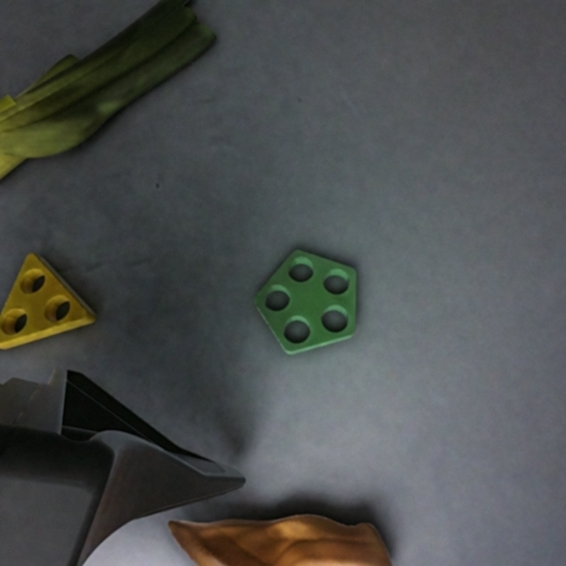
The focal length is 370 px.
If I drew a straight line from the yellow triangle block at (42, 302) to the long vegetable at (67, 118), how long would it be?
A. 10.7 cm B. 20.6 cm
A
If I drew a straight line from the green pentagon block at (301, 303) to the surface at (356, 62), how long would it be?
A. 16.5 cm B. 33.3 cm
A
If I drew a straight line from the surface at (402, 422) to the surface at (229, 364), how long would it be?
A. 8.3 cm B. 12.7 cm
A
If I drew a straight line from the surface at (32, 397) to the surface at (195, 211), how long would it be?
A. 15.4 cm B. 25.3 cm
A
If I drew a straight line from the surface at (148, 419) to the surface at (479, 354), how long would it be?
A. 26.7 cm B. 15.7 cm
B
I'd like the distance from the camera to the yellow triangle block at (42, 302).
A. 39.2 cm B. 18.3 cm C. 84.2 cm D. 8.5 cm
B
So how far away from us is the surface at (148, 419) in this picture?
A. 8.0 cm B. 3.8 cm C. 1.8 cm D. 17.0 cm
D
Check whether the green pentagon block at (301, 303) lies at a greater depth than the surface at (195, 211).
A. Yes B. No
B
